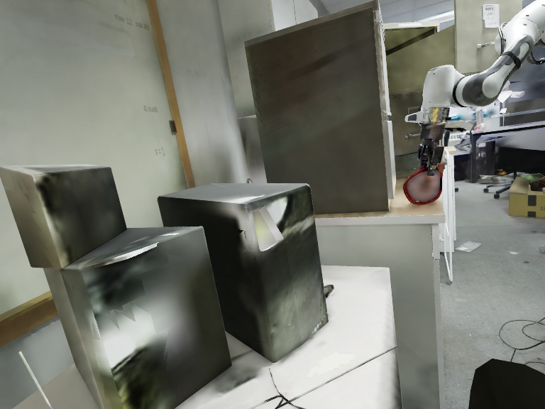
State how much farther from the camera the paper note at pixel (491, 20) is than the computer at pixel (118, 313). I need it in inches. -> 25.7 inches.
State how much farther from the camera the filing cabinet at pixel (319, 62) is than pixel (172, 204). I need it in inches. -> 7.3 inches.
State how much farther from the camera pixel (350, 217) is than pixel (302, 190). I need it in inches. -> 15.4 inches.
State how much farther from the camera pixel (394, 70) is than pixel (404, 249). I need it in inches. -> 16.3 inches.
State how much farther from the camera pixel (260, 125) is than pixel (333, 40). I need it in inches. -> 6.8 inches.
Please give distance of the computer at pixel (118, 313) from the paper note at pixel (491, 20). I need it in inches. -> 61.1 inches.
